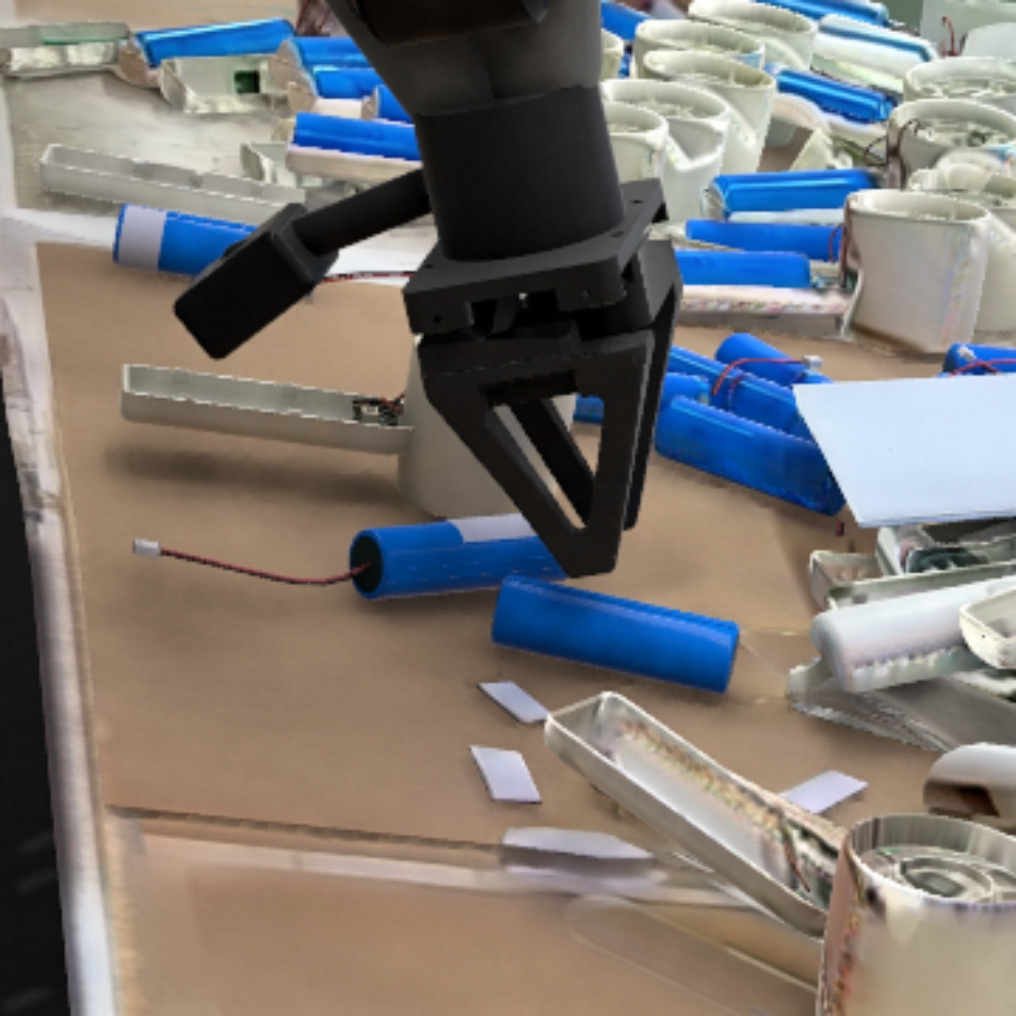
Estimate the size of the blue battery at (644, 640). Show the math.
Actual size ≈ 7.5 cm
Endpoints: (493, 607), (735, 660)
Size in the image = √((735 - 493)² + (660 - 607)²) = 248 px
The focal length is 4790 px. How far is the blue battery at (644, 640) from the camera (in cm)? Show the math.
Depth = focal length · actual size / size in the image = 4790 · 7.5 / 248 = 144.9 cm
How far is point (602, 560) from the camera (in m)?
1.436
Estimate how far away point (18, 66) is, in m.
1.986
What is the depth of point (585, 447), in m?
1.665
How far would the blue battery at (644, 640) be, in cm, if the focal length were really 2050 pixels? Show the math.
Depth = focal length · actual size / size in the image = 2050 · 7.5 / 248 = 62.0 cm
